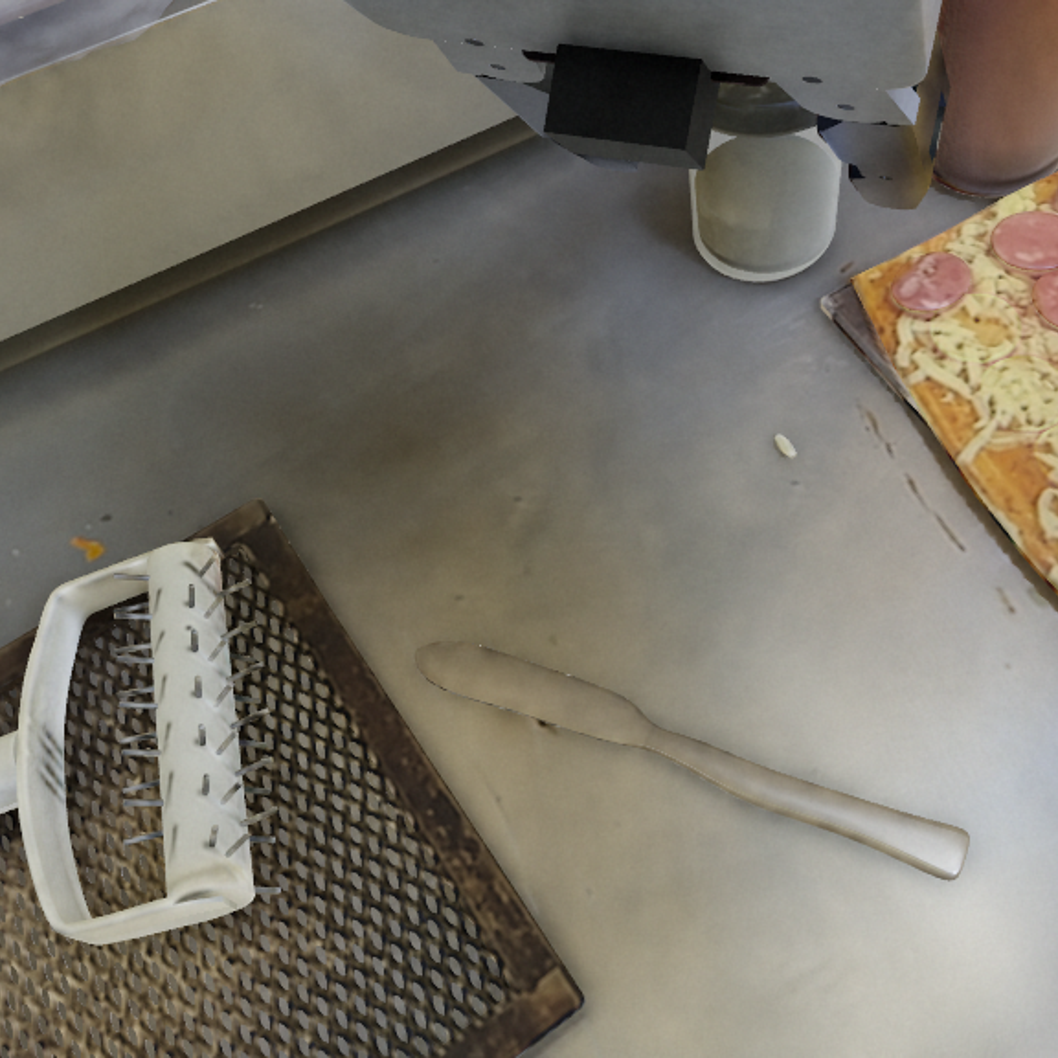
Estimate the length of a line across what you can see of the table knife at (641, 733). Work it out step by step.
Actual size ≈ 20.7 cm
Edge pixels: (417, 648), (965, 856)
Size in the image = sqrt((965 - 417)^2 + (856 - 648)^2) = 586 px
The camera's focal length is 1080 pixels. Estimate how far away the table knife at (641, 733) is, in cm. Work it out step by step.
Distance = focal length * actual size / size in the image = 1080 * 20.7 / 586 = 38.2 cm
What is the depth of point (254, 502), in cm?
44.4
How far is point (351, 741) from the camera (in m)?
0.388
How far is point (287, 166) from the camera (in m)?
0.465
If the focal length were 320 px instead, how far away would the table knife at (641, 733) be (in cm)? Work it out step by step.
Distance = focal length * actual size / size in the image = 320 * 20.7 / 586 = 11.3 cm
